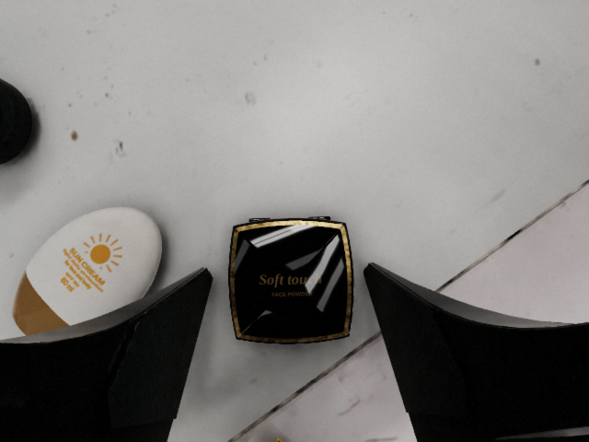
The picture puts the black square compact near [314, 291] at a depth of 0.135 metres.
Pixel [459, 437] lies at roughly 0.074 metres from the camera.
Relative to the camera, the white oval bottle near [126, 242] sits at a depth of 0.136 metres.
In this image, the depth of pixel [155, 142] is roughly 0.158 metres.
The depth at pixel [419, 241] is 0.154 metres.
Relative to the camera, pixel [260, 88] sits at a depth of 0.157 metres.
